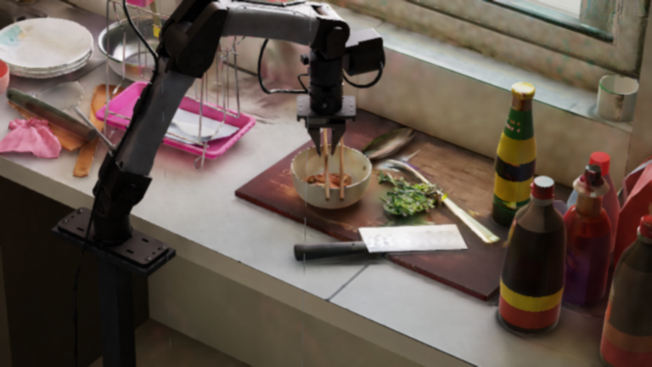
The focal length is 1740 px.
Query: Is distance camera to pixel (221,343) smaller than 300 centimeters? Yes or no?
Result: No.
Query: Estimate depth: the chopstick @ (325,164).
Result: Approx. 305 centimeters.
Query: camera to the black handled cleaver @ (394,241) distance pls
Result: Approx. 297 centimeters.
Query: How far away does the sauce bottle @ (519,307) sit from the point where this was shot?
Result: Approx. 277 centimeters.
